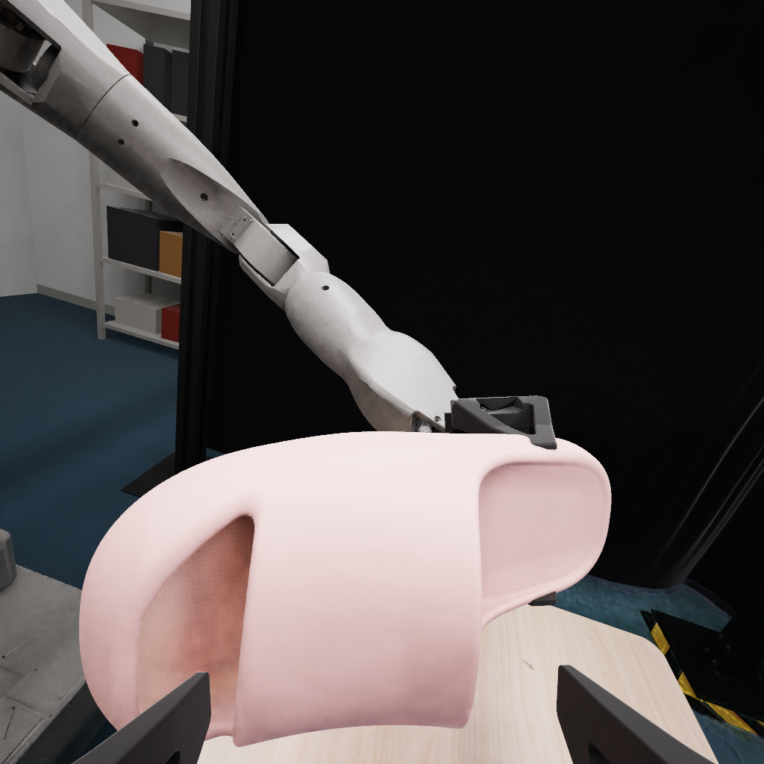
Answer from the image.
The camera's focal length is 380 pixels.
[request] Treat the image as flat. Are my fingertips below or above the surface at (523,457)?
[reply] below
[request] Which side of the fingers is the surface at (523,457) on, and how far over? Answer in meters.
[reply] right 0.070m
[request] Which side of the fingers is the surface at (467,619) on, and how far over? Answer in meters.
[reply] right 0.027m
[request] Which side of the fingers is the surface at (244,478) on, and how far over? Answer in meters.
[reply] left 0.050m
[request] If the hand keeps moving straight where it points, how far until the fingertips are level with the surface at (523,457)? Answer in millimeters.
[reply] 93mm
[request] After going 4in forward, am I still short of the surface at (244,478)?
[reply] no
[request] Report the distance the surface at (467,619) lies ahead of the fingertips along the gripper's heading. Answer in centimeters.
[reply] 2.2cm
